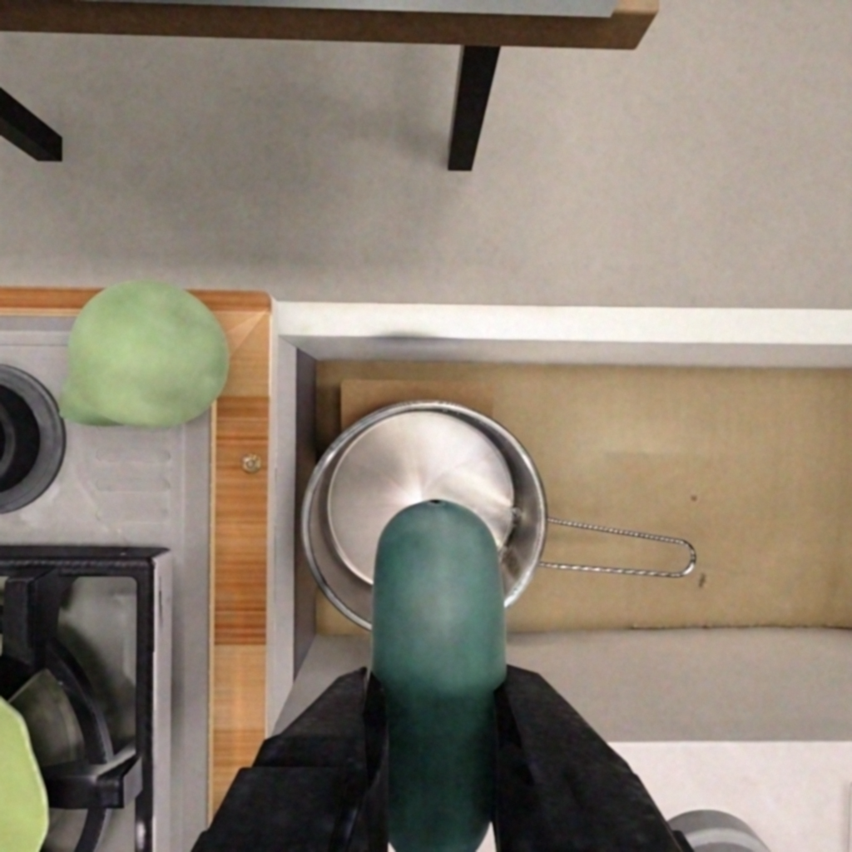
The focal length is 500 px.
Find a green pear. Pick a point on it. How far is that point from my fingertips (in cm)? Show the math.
Where the fingertips would meet: pixel (438, 717), depth ≈ 9.8 cm
Green pear: pixel (170, 352), depth ≈ 12.8 cm
Forward = object depth − fingertip depth = 12.8 − 9.8 = 3.0 cm
Right of the fingertips ≈ -6.7 cm
Down from the fingertips ≈ -7.5 cm
Straight-line distance = √(forward² + right² + down²) = √(3.0² + (-6.7)² + (-7.5)²) = 10.5 cm
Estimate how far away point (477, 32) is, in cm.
20.6
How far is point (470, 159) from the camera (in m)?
0.674
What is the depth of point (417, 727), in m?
0.082
